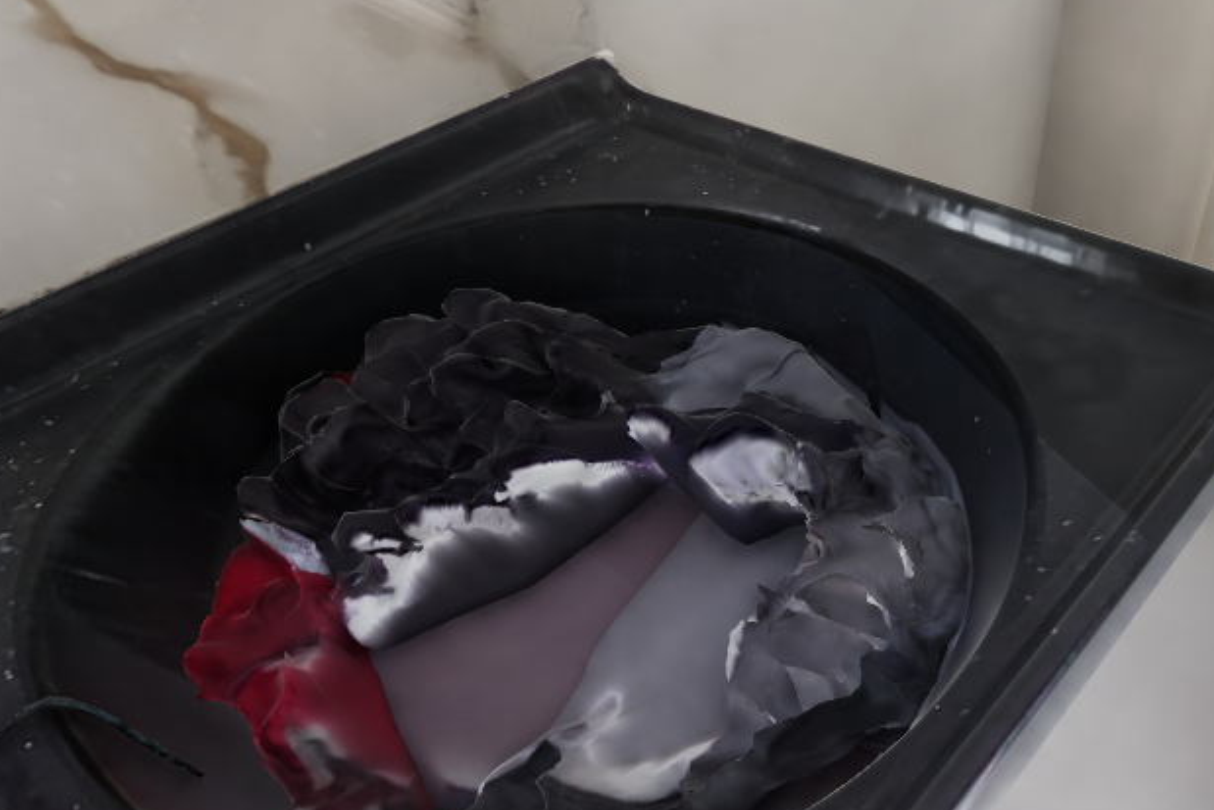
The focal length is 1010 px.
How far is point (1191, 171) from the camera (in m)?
1.37
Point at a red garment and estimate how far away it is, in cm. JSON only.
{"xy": [357, 748], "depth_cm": 45.3}
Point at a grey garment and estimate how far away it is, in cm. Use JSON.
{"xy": [773, 689], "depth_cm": 47.6}
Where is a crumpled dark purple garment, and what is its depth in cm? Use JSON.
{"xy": [759, 461], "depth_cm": 46.0}
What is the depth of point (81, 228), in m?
0.56
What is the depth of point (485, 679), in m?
0.51
